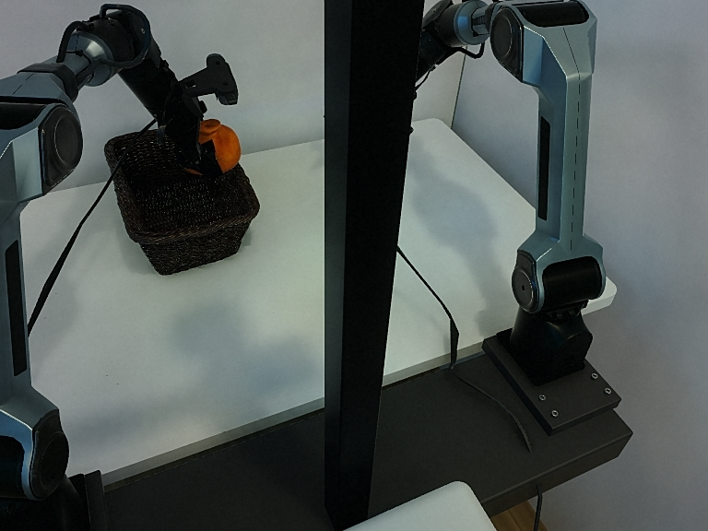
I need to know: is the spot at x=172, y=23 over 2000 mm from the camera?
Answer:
No.
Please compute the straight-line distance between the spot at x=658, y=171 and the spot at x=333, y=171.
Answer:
About 717 mm.
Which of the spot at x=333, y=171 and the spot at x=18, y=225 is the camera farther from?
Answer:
The spot at x=18, y=225.
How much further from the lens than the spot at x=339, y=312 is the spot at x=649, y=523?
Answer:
About 672 mm.
